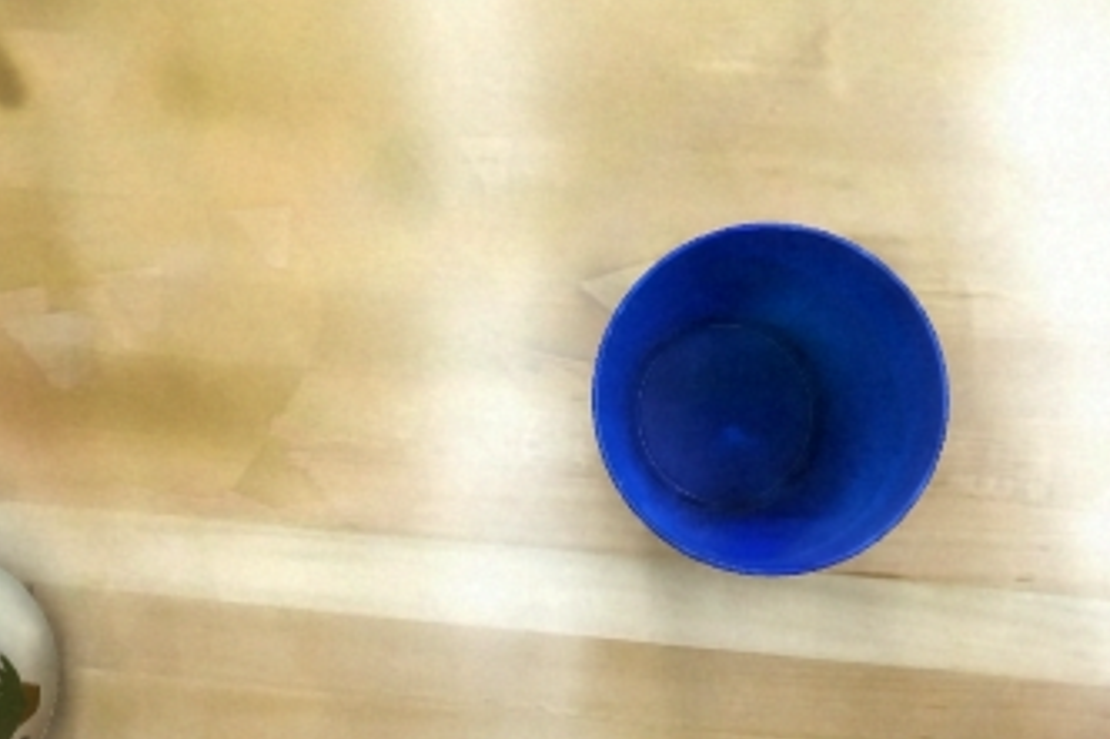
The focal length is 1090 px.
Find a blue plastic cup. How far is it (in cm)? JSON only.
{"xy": [790, 332], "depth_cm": 32.9}
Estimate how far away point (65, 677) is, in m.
0.36
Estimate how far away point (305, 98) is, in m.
0.36
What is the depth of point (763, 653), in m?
0.34
